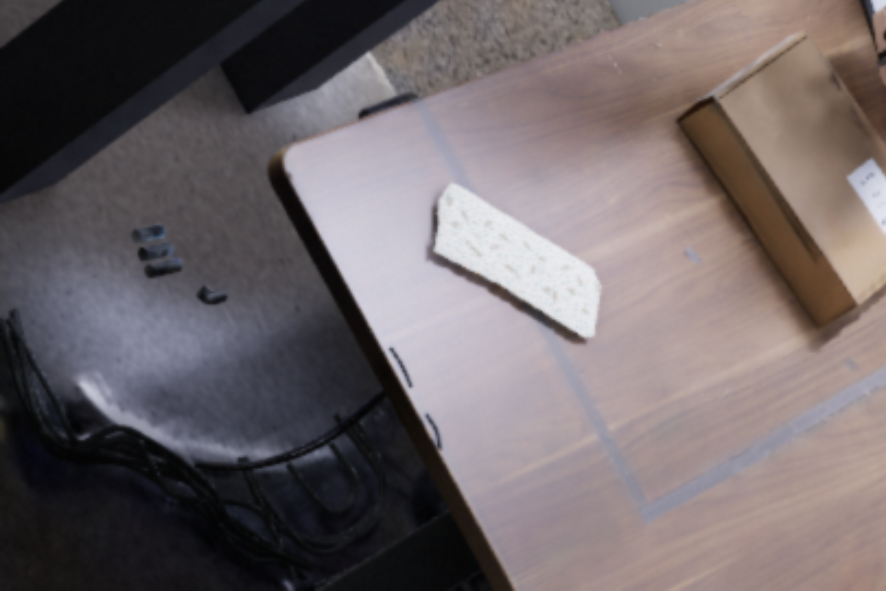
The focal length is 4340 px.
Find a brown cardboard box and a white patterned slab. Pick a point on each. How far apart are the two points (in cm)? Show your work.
Brown cardboard box: pixel (784, 154), depth ~ 473.4 cm
White patterned slab: pixel (548, 292), depth ~ 443.3 cm
Offset across the image ~ 26.9 cm
Depth offset = 473.4 - 443.3 = 30.1 cm
Distance = sqrt(offset across the image**2 + depth offset**2) = sqrt(26.9**2 + 30.1**2) = 40.4 cm
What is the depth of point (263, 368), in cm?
536.4
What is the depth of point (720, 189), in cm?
473.4
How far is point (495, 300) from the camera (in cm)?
439.0
